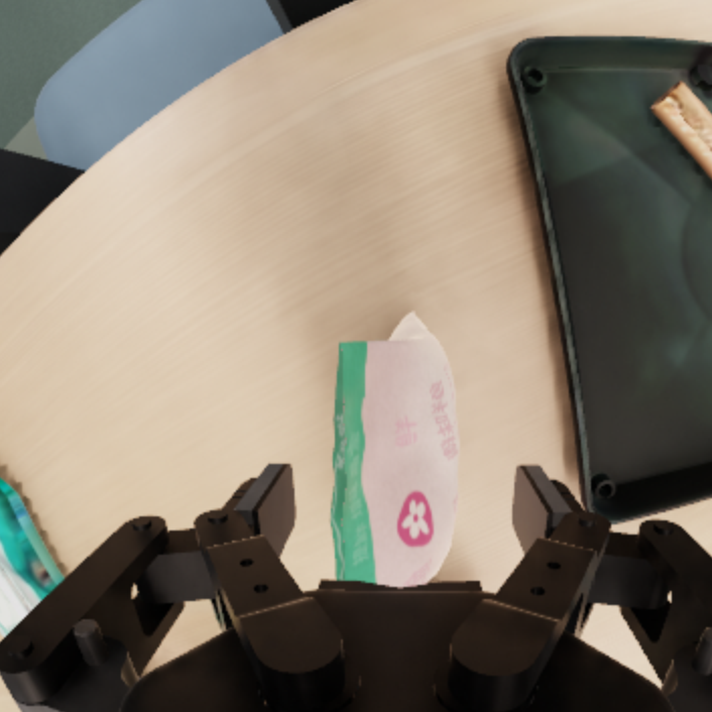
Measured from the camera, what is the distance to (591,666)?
0.055 meters

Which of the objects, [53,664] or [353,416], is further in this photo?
[353,416]

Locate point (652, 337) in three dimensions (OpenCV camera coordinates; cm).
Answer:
(17.5, -1.6, 25.1)

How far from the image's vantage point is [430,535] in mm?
154

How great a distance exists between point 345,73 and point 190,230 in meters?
0.130

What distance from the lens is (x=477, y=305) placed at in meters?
0.265

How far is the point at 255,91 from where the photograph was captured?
26.2cm

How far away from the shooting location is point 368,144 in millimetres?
260

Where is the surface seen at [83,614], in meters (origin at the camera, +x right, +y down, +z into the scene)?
(-0.050, 0.044, 0.069)

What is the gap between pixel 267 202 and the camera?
27.0cm

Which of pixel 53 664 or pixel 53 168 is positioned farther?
pixel 53 168

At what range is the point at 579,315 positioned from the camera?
0.835 feet

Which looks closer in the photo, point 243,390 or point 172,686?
point 172,686

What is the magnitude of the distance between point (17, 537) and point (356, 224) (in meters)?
0.331

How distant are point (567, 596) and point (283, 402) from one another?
23.4 centimetres

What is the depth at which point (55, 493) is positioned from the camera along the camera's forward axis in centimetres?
31.7

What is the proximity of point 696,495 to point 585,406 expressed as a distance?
91 millimetres
